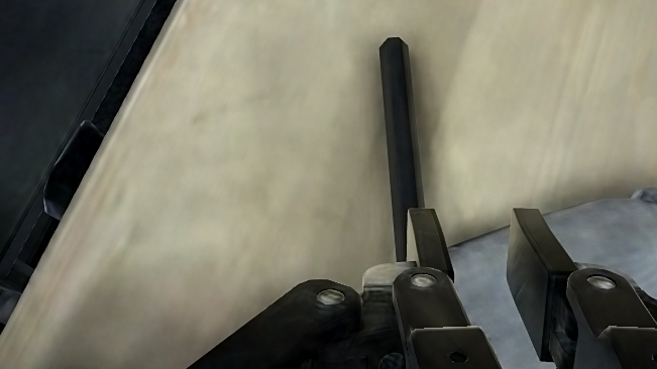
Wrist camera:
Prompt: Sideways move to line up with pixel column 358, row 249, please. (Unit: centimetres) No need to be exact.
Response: left: 3 cm

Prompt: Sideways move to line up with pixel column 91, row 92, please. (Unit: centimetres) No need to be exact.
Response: left: 18 cm

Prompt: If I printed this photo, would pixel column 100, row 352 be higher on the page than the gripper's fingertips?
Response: no

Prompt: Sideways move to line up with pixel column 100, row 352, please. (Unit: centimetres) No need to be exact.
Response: left: 11 cm

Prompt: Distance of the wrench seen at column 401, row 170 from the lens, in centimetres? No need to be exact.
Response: approximately 21 cm

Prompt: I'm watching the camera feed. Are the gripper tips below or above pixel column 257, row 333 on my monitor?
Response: above

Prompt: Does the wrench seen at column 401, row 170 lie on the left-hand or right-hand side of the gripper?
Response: left

